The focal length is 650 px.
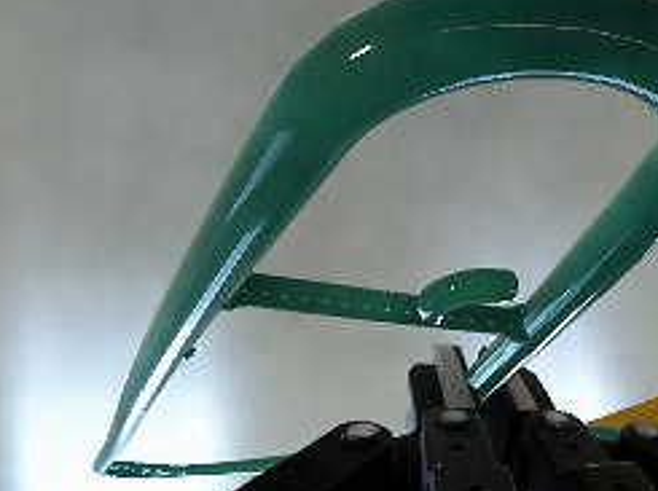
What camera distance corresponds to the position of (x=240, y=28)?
11.4cm

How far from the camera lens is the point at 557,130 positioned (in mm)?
151

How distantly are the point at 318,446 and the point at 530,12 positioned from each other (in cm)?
8.8

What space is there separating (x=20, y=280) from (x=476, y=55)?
0.643 feet

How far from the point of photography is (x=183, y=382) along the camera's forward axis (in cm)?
33.1

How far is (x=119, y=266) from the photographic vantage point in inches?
7.81

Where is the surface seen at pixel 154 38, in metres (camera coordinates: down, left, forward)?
(-0.038, 0.032, 0.113)

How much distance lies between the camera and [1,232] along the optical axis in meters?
0.17

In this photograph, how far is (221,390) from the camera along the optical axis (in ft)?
1.16

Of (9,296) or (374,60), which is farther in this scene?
(9,296)

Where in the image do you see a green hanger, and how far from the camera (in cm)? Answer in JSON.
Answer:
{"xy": [345, 97], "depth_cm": 4.5}

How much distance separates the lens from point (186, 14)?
109 millimetres

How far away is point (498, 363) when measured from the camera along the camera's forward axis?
118 mm

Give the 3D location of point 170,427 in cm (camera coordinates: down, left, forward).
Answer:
(13.0, 11.5, 44.3)

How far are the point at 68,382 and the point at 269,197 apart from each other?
0.30 m

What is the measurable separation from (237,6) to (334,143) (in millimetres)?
70
